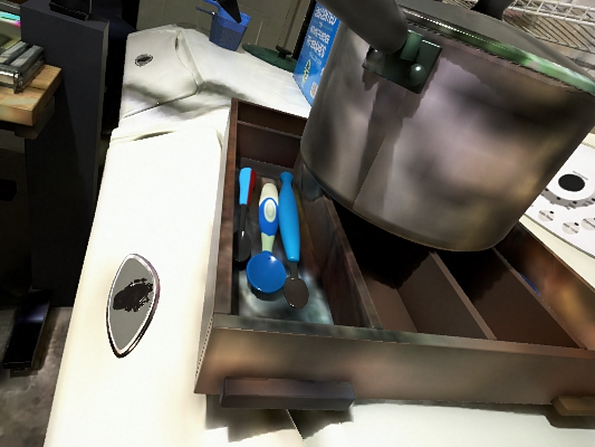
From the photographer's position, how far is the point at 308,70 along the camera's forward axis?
77.5cm

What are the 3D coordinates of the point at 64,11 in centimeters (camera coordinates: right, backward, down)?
(-48.2, -71.4, -43.7)

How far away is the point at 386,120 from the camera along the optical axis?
201mm

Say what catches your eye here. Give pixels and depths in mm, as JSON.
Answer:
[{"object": "gray saucepan", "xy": [415, 94], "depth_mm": 188}, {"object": "clear blue measuring cup", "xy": [222, 26], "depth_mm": 863}, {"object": "green round lid", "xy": [260, 53], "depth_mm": 983}, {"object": "utensil", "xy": [295, 295], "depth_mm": 199}, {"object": "spoon", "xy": [245, 240], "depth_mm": 223}]

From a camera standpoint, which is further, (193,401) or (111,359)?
(111,359)

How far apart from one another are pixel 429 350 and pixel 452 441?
6.0 cm

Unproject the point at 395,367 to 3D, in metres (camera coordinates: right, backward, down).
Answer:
(0.047, -0.165, 0.069)

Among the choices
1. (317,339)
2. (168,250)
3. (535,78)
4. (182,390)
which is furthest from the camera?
(168,250)

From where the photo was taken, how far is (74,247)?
1.008 meters

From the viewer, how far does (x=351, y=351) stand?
15.3 cm

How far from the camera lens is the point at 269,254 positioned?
21.7 centimetres

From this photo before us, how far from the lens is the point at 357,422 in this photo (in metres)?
0.173

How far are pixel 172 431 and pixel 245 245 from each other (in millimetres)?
107

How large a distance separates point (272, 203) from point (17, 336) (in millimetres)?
1035

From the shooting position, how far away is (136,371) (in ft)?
0.679

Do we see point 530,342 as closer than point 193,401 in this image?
No

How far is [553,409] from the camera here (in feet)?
0.758

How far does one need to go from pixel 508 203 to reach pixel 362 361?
13.8cm
